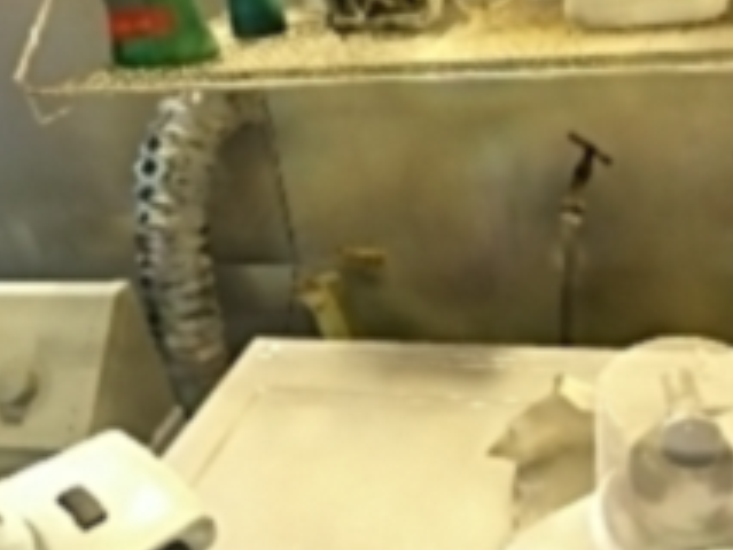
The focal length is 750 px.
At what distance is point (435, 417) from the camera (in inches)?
25.63

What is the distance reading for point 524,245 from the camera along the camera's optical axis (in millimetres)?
990

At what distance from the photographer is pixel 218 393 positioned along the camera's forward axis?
0.739 metres

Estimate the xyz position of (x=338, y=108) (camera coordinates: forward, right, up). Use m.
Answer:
(0.983, -0.021, 0.214)

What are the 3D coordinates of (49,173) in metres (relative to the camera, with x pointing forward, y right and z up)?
(1.202, -0.446, 0.150)

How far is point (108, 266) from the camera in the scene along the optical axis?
4.139 feet

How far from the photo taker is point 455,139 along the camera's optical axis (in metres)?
0.948

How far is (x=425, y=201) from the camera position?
1.008 meters

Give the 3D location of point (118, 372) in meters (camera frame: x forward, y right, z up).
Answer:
(0.797, -0.233, -0.098)

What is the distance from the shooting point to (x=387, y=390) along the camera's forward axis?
0.693 meters

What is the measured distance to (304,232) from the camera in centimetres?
110.0

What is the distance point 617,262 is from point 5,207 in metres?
0.935

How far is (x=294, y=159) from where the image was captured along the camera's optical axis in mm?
1045

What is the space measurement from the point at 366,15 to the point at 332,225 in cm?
38.7
